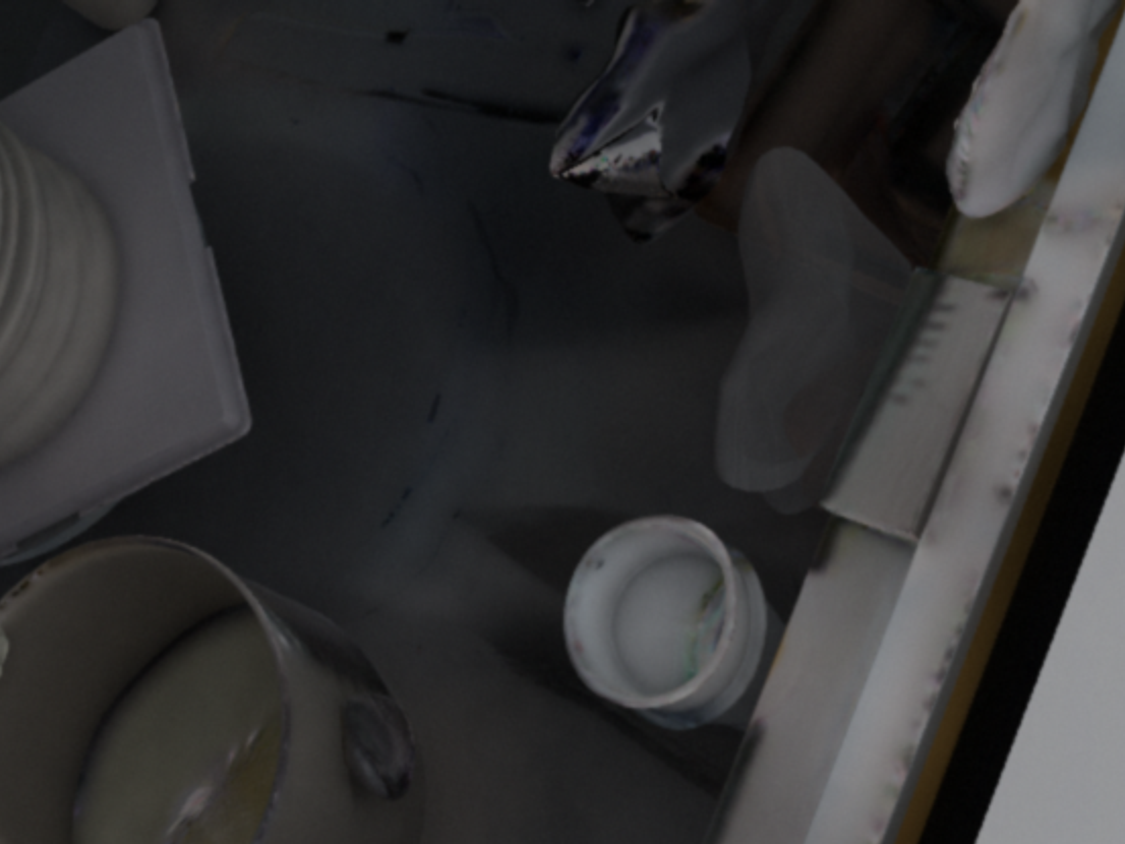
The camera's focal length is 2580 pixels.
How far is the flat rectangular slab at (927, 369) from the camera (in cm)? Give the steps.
Physical span ≈ 11.7 cm
Opposite edges: (867, 524), (963, 278)
Span in the image = sqrt((963 - 867)^2 + (524 - 278)^2) = 264 px
Depth = focal length * physical span / span in the image = 2580 * 11.7 / 264 = 114.3 cm
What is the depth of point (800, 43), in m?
1.430
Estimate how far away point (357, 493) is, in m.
1.558
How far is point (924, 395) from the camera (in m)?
1.130
